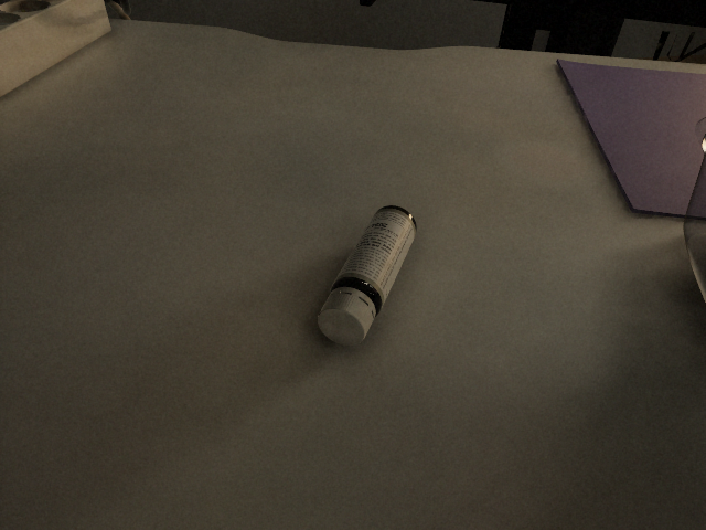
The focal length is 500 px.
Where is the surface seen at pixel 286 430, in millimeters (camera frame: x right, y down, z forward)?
(-24, 60, 182)

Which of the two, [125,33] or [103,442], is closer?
[103,442]

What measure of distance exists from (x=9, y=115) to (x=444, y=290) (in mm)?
339

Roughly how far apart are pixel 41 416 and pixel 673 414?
0.780 ft

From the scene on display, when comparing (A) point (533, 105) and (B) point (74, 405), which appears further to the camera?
(A) point (533, 105)

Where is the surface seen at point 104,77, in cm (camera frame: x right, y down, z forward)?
(-20.9, -15.7, 42.1)

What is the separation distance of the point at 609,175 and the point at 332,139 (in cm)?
18.8

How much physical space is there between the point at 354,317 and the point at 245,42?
40.7 centimetres

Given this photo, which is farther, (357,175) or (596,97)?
(596,97)

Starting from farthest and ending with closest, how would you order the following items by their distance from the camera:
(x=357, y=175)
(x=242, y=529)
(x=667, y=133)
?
(x=667, y=133)
(x=357, y=175)
(x=242, y=529)

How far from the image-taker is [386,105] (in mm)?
402

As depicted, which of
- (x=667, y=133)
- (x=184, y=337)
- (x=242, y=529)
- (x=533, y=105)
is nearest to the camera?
(x=242, y=529)

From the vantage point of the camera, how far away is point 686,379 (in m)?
0.21

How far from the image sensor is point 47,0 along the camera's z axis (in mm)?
439

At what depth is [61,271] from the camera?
0.24m

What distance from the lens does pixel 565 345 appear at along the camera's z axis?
0.22 m

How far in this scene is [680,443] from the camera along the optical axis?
0.18 metres

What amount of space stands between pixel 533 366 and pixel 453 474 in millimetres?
62

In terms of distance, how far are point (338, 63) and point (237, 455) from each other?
1.284 feet

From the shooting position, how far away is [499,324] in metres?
0.23

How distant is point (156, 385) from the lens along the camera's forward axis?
0.637 ft

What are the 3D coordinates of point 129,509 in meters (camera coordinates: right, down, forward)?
(-0.071, 0.078, 0.159)

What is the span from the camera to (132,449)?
0.571ft
